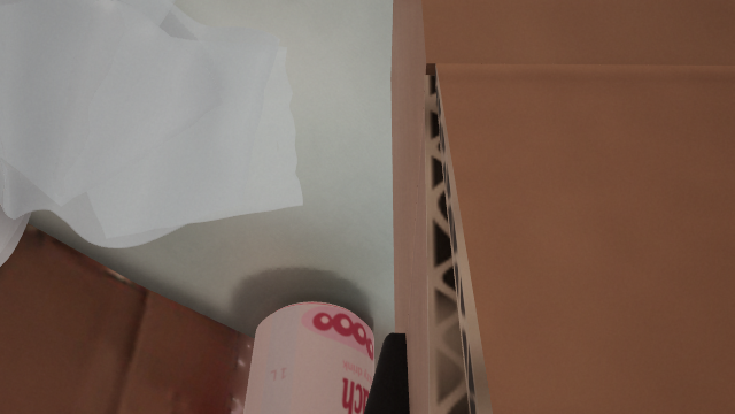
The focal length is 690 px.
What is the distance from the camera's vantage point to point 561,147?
2.41 inches

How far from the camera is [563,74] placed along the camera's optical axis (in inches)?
2.81

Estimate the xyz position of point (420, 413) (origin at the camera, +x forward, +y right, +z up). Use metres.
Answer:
(0.074, 0.006, -0.022)

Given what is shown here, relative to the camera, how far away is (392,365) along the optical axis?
0.107 metres

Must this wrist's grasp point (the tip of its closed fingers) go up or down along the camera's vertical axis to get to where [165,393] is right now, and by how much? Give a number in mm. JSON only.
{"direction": "down", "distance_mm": 88}

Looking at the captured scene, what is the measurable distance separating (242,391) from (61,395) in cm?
12.4

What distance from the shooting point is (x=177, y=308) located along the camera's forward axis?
0.460 meters

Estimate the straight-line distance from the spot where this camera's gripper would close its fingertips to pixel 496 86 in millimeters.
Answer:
65

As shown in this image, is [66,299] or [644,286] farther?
[66,299]

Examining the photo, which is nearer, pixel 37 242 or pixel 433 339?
pixel 433 339

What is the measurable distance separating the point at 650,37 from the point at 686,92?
11 millimetres

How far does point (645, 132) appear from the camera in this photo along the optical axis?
6.2 centimetres

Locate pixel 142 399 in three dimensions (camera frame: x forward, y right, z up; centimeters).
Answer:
(41.0, -13.3, -11.4)

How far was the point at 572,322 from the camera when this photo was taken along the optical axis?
4.6 cm

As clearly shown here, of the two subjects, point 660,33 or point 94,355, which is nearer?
point 660,33

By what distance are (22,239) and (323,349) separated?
0.612ft

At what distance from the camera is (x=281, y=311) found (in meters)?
0.452

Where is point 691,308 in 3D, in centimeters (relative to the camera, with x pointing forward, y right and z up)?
(4.7, 2.2, -0.7)

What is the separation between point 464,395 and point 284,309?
408 millimetres

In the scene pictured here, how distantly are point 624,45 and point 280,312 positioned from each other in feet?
1.297

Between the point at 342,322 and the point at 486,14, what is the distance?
380 millimetres

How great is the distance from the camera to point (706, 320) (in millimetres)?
46

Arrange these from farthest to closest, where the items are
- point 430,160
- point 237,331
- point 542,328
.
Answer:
point 237,331, point 430,160, point 542,328

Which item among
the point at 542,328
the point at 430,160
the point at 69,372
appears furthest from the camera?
the point at 69,372

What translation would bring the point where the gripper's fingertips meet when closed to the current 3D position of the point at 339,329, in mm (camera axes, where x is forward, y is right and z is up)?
(320, -26, -52)

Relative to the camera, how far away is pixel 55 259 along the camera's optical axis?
0.408m

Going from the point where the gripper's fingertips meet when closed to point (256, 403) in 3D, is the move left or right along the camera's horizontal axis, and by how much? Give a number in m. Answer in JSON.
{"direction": "left", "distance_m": 0.075}
